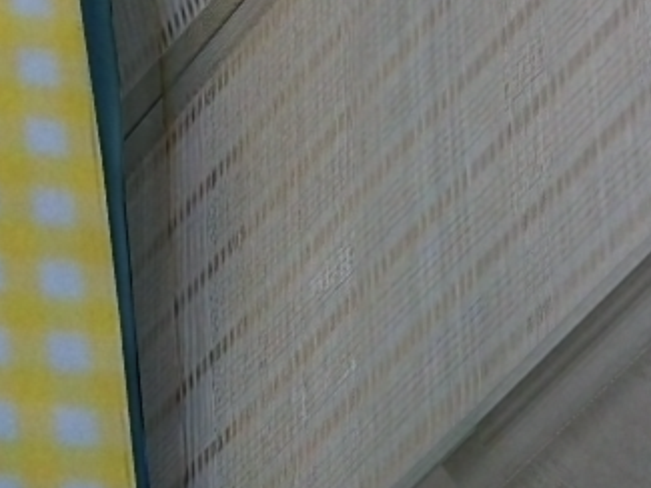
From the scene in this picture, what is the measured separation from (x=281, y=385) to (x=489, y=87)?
1.010ft

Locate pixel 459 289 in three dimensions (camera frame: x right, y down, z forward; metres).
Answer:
(0.080, 0.027, 2.765)

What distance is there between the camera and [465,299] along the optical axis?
2754 millimetres

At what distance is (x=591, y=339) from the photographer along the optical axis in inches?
100.93

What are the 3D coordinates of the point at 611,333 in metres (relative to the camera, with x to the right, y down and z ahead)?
(0.157, 0.049, 2.549)

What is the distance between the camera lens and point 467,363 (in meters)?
2.73

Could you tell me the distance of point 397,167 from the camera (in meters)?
2.88

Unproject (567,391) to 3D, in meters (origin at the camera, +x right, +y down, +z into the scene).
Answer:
(0.135, 0.082, 2.594)

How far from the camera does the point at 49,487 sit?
9.769 ft

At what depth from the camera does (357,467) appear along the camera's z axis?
2851 millimetres

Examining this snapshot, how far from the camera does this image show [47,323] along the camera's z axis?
3038mm

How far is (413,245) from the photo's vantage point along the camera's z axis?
2838mm

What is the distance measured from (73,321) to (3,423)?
0.10m

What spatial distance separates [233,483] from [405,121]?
29.7 centimetres

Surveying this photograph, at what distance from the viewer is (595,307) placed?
2.55m
